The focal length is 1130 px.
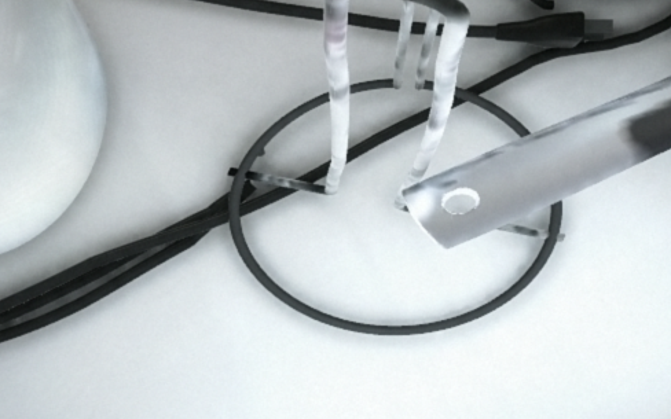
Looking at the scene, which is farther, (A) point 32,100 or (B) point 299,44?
(B) point 299,44

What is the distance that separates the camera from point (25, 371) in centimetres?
52.0

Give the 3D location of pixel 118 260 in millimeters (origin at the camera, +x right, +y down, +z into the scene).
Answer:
(-98, 24, 523)

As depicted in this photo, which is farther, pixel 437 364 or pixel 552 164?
pixel 437 364

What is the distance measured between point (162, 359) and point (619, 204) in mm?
225

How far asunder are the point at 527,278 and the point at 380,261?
0.069 metres

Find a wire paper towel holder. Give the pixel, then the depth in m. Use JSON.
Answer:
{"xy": [332, 21], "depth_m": 0.281}

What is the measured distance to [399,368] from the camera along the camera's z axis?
0.516 meters

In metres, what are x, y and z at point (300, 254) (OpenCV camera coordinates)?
(-0.016, 0.021, 0.528)

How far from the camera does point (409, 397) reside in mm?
514

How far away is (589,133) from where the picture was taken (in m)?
0.434

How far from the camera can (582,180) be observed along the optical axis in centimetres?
42.8

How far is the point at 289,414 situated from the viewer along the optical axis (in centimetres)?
51.3

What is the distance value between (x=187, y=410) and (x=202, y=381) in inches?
0.58

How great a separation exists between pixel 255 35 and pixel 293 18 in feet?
0.066

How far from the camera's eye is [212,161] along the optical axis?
0.538 meters

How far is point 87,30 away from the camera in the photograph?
525 millimetres

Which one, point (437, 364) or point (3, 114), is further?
point (437, 364)
